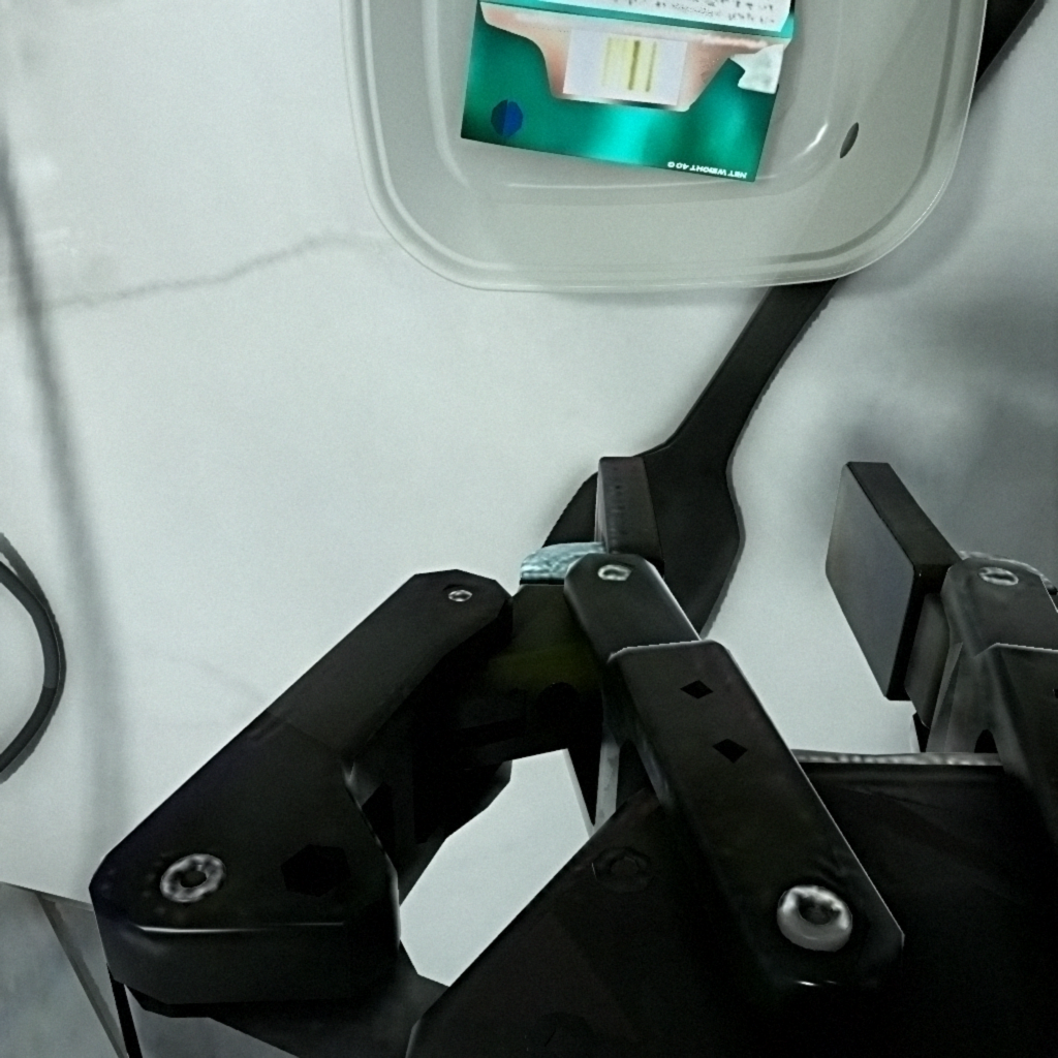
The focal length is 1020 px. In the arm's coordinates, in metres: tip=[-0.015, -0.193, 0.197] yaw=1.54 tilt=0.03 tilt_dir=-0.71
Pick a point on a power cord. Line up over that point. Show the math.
Power cord: pixel (41, 628)
Spot straight below the gripper: (652, 250)
Error right in the image: about -0.232 m
Error up in the image: about -0.154 m
Image right, in the arm's axes = (cos(yaw), sin(yaw)) = (cos(1.54), sin(1.54)) = (0.031, 1.000)
Image up, in the arm's axes = (-sin(yaw), cos(yaw)) = (-1.000, 0.031)
Move = error right * image right + error up * image up = -0.232 * (0.031, 1.000) + (-0.154) * (-1.000, 0.031) = (0.147, -0.237) m
Target = tip + move = (-0.015, -0.193) + (0.147, -0.237) = (0.132, -0.430) m
Distance to move = sqrt(0.147^2 + (-0.237)^2) = 0.279 m
Lined up before moving (within 0.02 m)? 0.279 >= 0.02, so no
